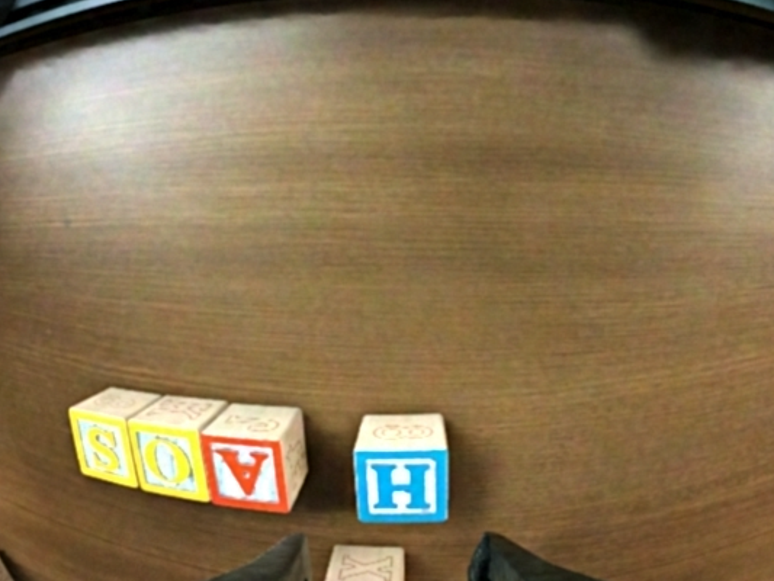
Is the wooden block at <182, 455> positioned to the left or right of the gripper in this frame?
left
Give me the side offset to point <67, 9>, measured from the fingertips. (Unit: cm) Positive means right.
-14.2
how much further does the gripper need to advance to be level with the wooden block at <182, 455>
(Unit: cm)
3.5
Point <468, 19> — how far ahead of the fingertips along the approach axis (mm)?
57
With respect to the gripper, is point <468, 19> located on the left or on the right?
right
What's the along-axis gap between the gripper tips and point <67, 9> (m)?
0.042
